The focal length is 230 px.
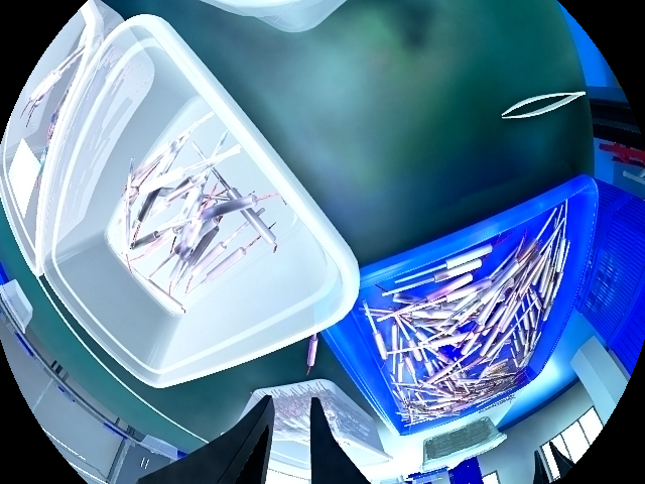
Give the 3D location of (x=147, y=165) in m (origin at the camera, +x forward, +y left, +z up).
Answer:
(0.107, 0.105, 0.046)

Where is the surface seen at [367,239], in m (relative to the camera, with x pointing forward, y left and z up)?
(0.135, -0.026, 0.001)

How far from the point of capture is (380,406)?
0.598 ft

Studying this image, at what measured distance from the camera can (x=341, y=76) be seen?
0.095 meters

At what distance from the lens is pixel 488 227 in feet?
0.326

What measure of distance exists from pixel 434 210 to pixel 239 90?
129 mm

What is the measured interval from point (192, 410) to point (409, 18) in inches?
21.13

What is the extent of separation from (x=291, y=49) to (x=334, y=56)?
0.022 metres

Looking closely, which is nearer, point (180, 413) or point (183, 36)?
point (183, 36)

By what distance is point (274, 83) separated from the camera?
9.7cm

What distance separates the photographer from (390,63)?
0.091m

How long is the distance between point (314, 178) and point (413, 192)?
5.5 cm

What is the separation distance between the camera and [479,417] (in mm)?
309

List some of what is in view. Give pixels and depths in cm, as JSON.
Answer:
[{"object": "slim white cylinder", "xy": [476, 253], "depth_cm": 12.7}, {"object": "cylindrical components", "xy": [188, 237], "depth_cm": 11.0}, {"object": "metal tweezers", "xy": [512, 108], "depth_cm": 8.8}]

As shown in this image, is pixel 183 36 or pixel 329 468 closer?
pixel 329 468

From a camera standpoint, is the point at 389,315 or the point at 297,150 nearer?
the point at 297,150

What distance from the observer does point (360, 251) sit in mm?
138

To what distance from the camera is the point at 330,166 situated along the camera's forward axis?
0.383 feet
